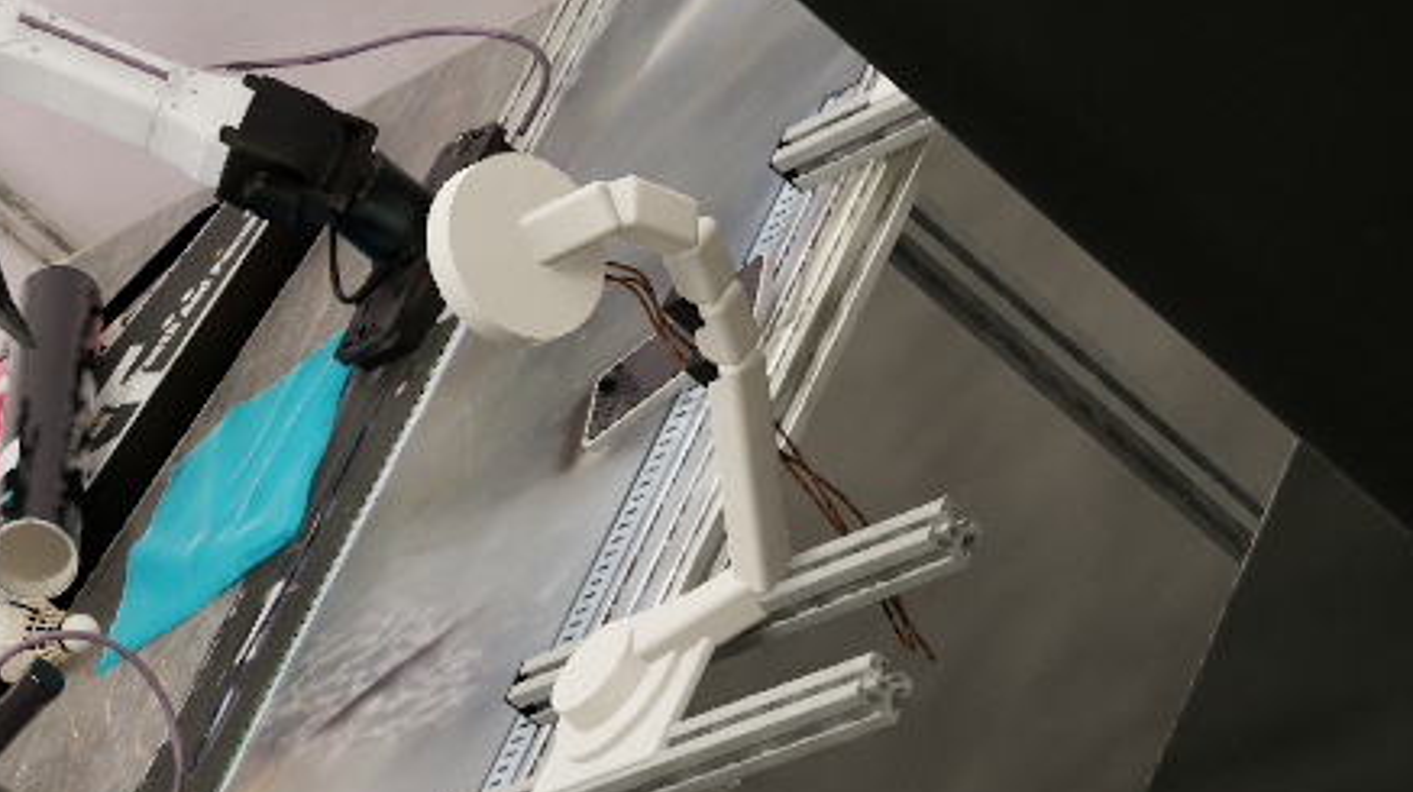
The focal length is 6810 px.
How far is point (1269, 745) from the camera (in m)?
3.824
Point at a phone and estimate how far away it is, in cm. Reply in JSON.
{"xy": [619, 396], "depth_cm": 423.6}
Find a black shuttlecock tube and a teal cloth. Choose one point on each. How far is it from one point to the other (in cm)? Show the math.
Black shuttlecock tube: pixel (63, 389), depth: about 486.8 cm
Teal cloth: pixel (224, 489), depth: about 470.8 cm
Gap in the image plane: about 14.0 cm
Depth gap = 486.8 - 470.8 = 16.0 cm
Straight-line distance = sqrt(gap in the image plane^2 + depth gap^2) = sqrt(14.0^2 + 16.0^2) = 21.3 cm
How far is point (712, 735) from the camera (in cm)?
375.6
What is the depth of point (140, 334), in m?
4.963
